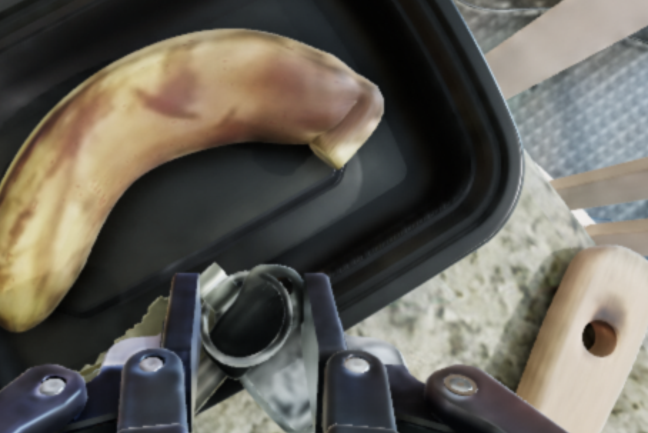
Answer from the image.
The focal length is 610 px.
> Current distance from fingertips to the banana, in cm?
roughly 7.7 centimeters
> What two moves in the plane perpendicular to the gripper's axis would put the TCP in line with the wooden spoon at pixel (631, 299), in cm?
14.0 centimeters to the right / 2.8 centimeters down
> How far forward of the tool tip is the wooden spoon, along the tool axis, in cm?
roughly 5.0 centimeters
